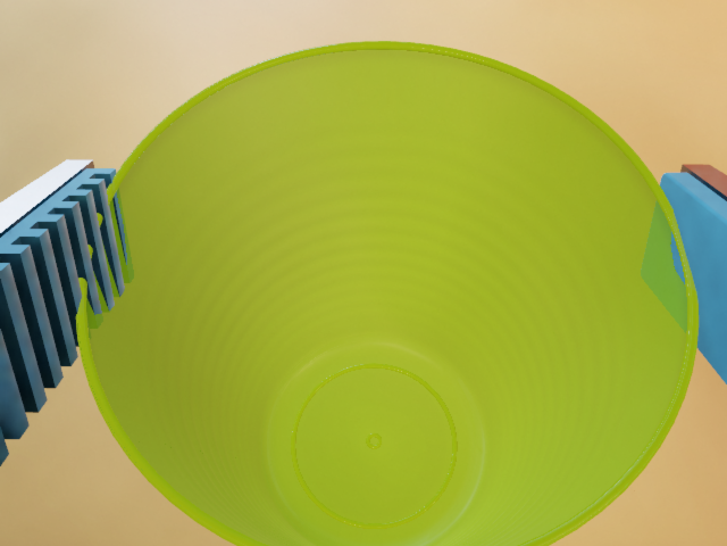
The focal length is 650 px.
spatial distance the spot at pixel column 63, row 290 to the green plastic cup at column 450, row 355 (centimetres):
10.1
nearer to lens (the green plastic cup at column 450, row 355 / the spot at pixel column 603, row 66):
green plastic cup at column 450, row 355
shallower of the spot at pixel column 63, row 290 and the spot at pixel column 63, row 73:
spot at pixel column 63, row 290
